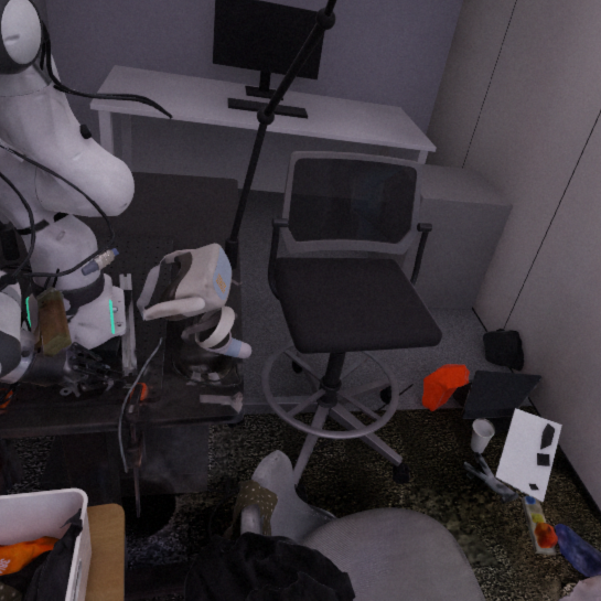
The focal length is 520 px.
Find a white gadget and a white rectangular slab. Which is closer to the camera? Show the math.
White gadget: pixel (192, 292), depth ≈ 97.8 cm
White rectangular slab: pixel (532, 430), depth ≈ 201.7 cm
Depths: 97.8 < 201.7
Closer to the camera: white gadget
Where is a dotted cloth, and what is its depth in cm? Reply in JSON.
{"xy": [245, 498], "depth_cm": 87.1}
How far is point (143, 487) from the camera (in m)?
1.581
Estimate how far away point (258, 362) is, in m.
2.315
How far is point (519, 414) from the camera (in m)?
2.048
